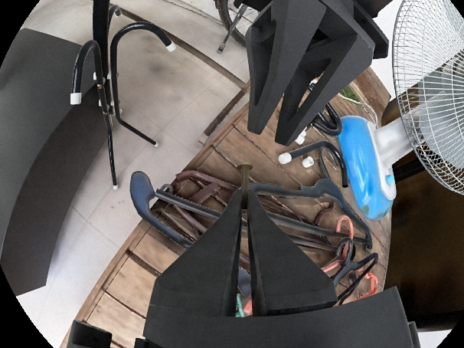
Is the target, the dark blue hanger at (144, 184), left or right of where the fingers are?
Left
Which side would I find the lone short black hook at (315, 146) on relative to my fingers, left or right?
Right
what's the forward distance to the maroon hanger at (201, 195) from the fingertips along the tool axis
2.0 inches
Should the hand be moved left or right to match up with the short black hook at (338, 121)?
Right
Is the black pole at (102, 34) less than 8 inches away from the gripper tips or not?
No
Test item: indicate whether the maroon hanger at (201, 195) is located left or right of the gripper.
Left
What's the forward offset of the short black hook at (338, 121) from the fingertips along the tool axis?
11.3 inches
